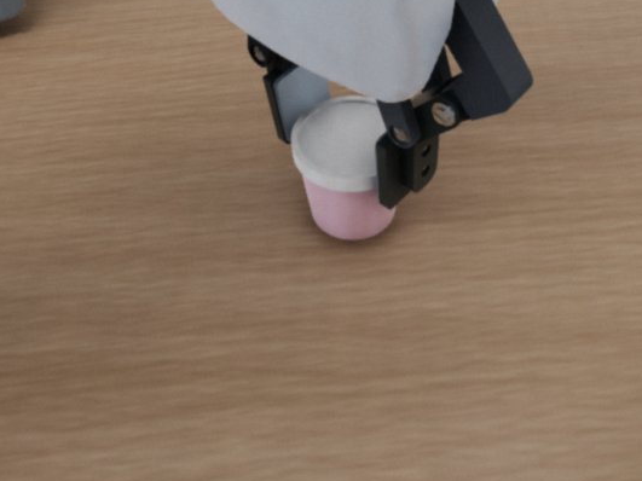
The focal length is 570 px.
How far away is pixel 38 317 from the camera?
0.276 m

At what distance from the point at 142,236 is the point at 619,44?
1.078 feet

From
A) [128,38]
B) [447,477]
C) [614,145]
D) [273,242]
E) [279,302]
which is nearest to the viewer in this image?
[447,477]

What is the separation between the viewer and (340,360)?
0.251m

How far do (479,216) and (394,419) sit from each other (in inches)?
4.69

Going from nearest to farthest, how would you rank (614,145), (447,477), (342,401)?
(447,477) < (342,401) < (614,145)

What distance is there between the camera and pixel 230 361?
0.255m

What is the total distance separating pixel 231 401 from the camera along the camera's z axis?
24.3 cm

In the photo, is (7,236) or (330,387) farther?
(7,236)

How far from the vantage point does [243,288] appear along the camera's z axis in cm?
27.8

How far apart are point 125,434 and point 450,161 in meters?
0.218

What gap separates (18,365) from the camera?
10.26 inches

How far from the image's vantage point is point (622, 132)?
32.7 centimetres

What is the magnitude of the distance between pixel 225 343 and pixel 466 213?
14.1 cm

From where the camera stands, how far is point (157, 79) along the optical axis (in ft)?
1.266

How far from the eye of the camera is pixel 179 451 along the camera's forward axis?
0.231 meters

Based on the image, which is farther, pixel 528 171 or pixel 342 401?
pixel 528 171

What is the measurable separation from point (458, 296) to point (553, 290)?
1.75 inches

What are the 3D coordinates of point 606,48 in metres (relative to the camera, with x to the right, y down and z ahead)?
(0.188, -0.126, 0.374)

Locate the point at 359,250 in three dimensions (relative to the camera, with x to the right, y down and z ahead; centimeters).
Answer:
(2.0, 0.5, 28.8)

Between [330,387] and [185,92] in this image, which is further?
[185,92]

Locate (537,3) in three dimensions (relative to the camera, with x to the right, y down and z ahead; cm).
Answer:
(15.6, -17.1, 41.2)

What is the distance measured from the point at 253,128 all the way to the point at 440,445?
0.705 ft
